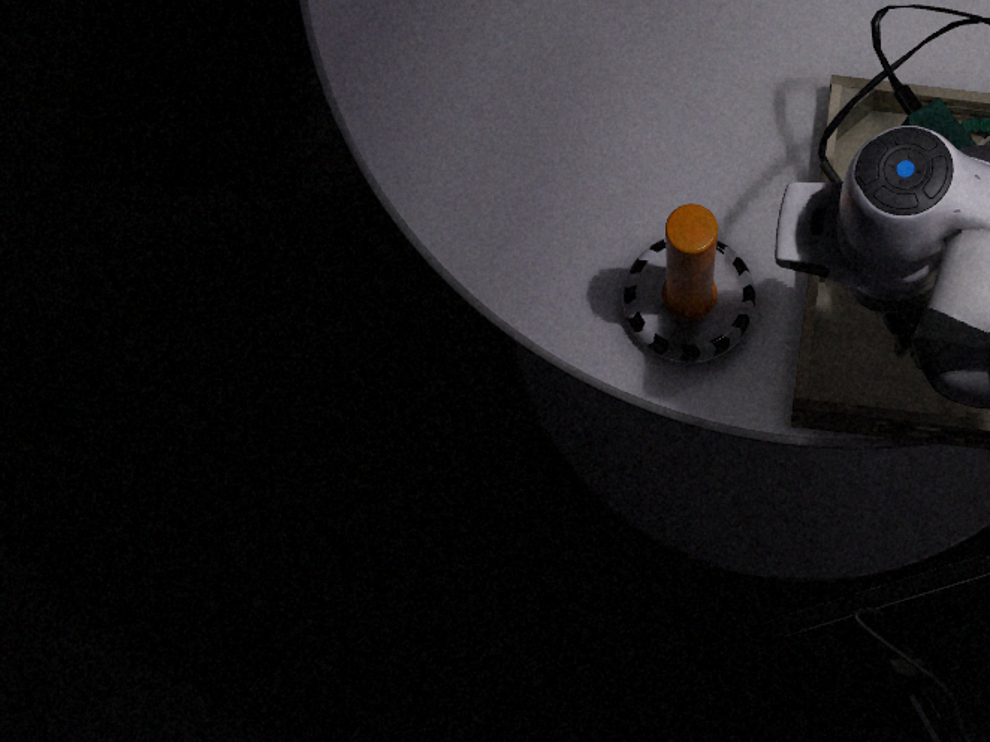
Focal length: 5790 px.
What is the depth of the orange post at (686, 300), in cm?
471.3
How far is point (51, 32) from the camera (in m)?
5.826
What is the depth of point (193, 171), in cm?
578.1
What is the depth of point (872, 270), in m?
4.257
